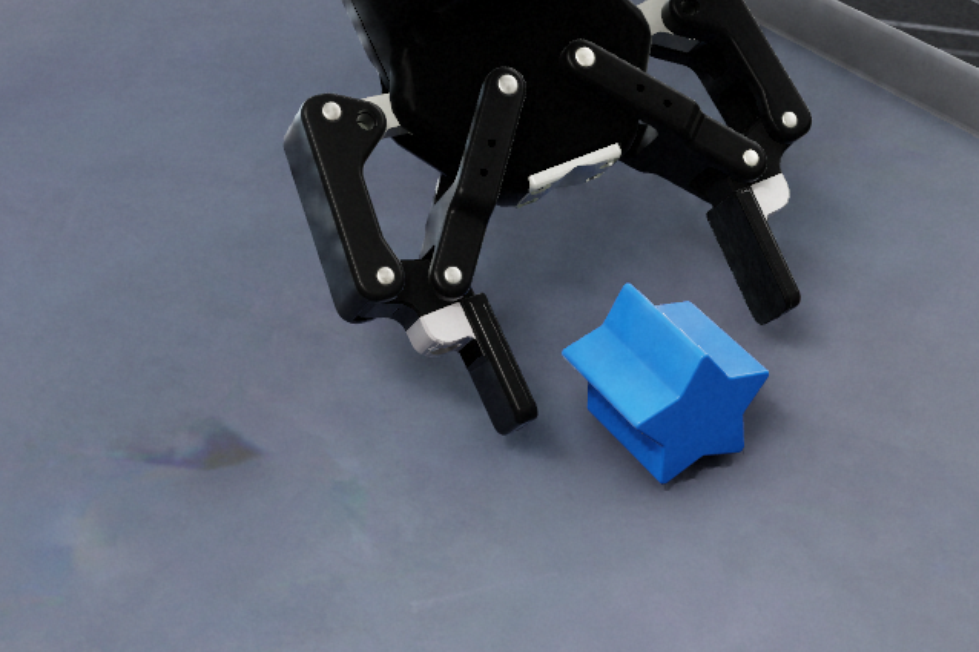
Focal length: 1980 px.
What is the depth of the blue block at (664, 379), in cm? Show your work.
Real size: about 5.3 cm
Edges: (603, 323), (741, 451)
Size in the image = sqrt((741 - 603)^2 + (451 - 323)^2) = 188 px
Depth = focal length * real size / size in the image = 1980 * 5.3 / 188 = 55.8 cm
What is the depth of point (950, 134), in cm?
68.7
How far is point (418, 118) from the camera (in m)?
0.549
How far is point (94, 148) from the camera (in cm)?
69.5
